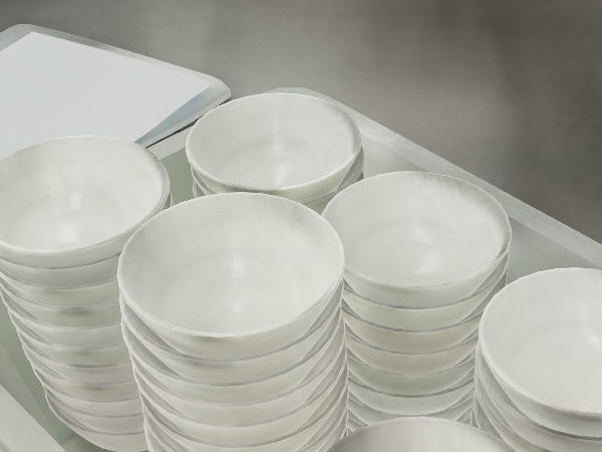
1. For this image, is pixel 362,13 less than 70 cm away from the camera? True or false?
False.
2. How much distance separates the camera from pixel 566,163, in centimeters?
69.2 cm.
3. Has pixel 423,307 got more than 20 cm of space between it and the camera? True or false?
True.
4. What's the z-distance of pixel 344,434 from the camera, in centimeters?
42.0 cm.
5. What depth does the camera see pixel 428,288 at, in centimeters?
41.8 cm.
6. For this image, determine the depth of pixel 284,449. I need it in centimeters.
38.5 cm.
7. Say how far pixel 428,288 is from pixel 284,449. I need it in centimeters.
8.1 cm.
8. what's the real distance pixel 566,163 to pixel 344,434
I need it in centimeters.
32.7 cm.
